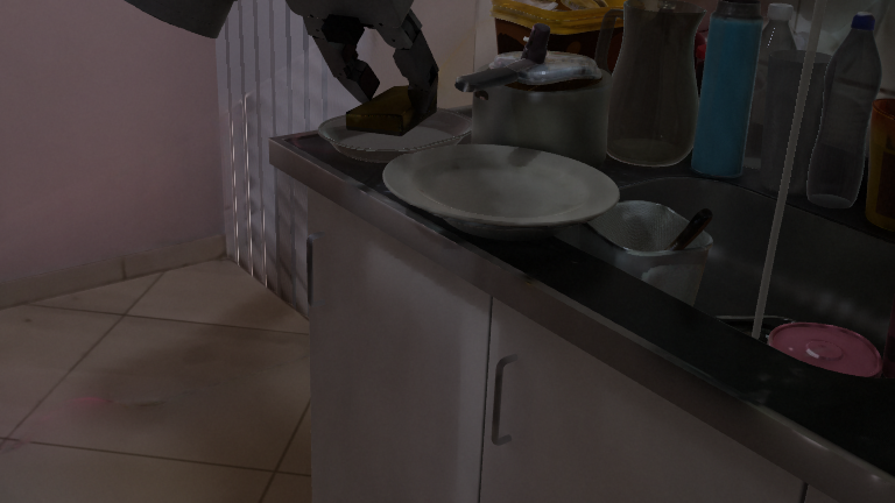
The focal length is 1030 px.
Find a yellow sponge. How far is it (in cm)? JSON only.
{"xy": [395, 115], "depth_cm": 128.8}
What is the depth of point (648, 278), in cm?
106.1
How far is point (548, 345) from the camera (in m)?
1.029
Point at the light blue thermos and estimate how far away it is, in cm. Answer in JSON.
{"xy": [727, 49], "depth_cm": 123.1}
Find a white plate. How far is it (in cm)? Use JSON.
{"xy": [533, 191], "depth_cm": 113.2}
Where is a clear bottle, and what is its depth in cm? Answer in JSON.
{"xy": [845, 100], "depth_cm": 115.4}
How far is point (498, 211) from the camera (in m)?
1.067
